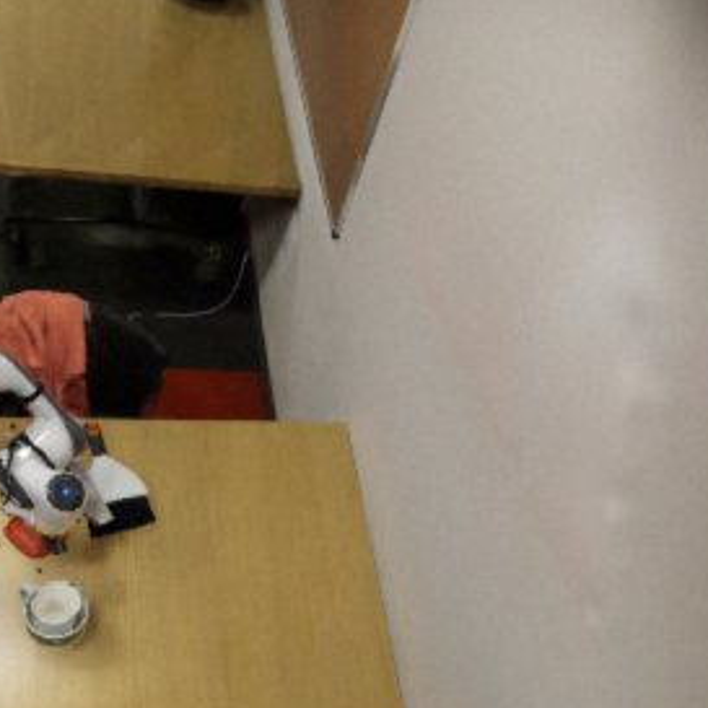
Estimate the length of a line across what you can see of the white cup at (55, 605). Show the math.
Physical span ~ 9.9 cm
Opposite edges: (55, 583), (55, 634)
Span in pixels = 634 - 583 = 51 px
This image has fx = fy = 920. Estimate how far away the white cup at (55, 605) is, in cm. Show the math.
Distance = focal length * physical span / span in pixels = 920 * 9.9 / 51 = 178.6 cm
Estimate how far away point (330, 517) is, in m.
2.132
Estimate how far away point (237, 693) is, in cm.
184.3
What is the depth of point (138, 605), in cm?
189.8
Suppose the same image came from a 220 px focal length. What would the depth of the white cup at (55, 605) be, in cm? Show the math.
Distance = focal length * physical span / span in pixels = 220 * 9.9 / 51 = 42.7 cm
